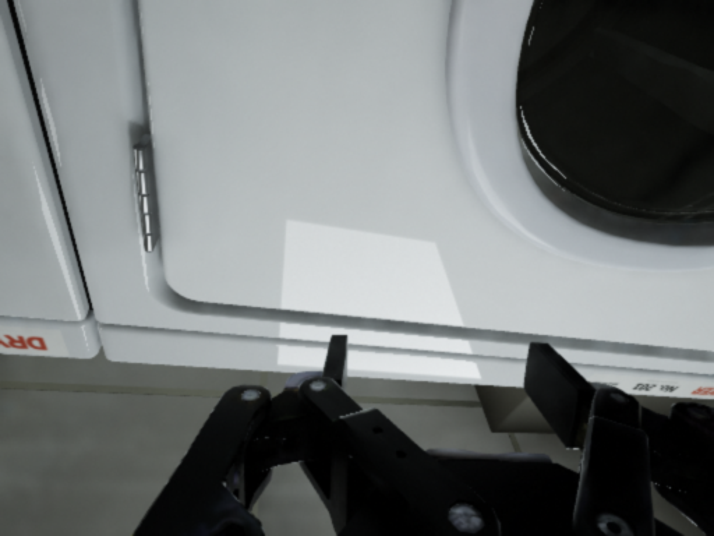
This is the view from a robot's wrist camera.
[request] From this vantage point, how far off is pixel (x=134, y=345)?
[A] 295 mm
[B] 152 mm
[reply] [A] 295 mm
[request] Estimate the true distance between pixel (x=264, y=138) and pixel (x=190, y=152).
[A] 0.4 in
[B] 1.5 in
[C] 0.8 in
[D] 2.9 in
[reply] [B] 1.5 in
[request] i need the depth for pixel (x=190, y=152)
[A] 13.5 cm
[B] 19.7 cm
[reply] [B] 19.7 cm
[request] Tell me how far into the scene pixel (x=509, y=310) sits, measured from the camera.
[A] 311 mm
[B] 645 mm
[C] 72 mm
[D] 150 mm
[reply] [A] 311 mm
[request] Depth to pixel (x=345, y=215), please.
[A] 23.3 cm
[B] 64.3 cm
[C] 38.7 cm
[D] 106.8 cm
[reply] [A] 23.3 cm
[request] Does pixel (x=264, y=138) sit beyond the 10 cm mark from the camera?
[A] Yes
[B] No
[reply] [A] Yes
